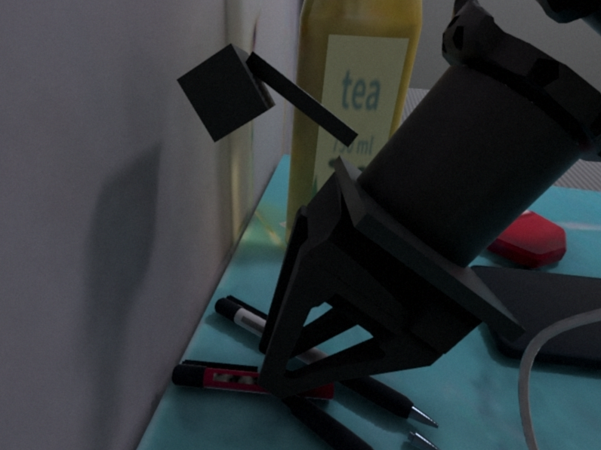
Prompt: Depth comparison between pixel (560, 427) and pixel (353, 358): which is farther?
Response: pixel (560, 427)

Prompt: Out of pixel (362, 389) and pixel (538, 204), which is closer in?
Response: pixel (362, 389)

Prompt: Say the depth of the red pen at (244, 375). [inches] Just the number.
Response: 8.0

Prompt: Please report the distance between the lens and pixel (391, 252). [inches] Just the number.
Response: 4.9

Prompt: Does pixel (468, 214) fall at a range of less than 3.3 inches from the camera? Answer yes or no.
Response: no

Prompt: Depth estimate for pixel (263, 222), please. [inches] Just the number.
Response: 13.9

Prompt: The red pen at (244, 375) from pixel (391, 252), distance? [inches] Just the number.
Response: 4.7

